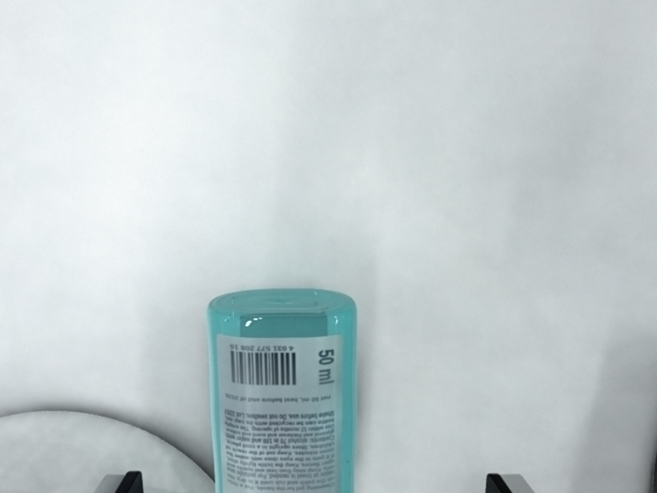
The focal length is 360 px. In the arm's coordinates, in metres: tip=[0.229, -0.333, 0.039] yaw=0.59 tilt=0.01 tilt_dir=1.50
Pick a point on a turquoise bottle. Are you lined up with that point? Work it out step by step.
Turquoise bottle: pixel (308, 386)
Going straight down, the gripper lands at: (311, 421)
Error right in the image ≈ -0.001 m
Error up in the image ≈ 0.011 m
Image right, in the arm's axes = (cos(yaw), sin(yaw)) = (cos(0.59), sin(0.59)) = (0.831, 0.556)
Image up, in the arm's axes = (-sin(yaw), cos(yaw)) = (-0.556, 0.831)
Move = error right × image right + error up × image up = -0.001 × (0.831, 0.556) + 0.011 × (-0.556, 0.831) = (-0.007, 0.009) m
New position = tip + move = (0.229, -0.333) + (-0.007, 0.009) = (0.222, -0.324) m
Length of the move = √((-0.007)² + 0.009²) = 0.011 m
Lined up (within 0.02 m)? 0.011 < 0.02, so yes
